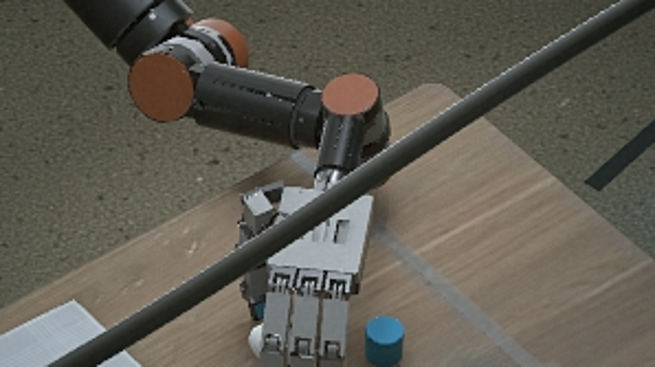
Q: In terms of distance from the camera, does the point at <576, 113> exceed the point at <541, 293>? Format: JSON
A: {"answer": true}
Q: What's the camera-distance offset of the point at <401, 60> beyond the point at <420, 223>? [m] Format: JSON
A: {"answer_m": 1.58}
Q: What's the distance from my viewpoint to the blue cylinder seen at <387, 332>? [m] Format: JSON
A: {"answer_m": 4.29}
